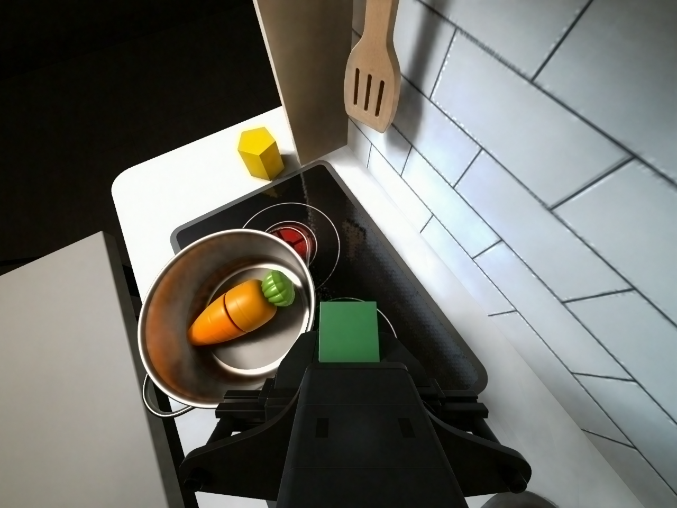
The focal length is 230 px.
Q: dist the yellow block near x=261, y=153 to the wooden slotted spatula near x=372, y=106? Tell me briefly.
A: Roughly 4.9 in.
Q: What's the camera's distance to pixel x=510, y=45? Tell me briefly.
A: About 4.0 in.
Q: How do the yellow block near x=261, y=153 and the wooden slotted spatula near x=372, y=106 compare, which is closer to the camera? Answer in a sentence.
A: The wooden slotted spatula is closest.
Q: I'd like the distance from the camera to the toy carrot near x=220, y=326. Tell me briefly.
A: 6.7 in or so.
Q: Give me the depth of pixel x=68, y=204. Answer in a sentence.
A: It's about 36.4 in away.
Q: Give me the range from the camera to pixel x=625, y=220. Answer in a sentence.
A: Pixel x=625, y=220 sits about 3.8 in away.
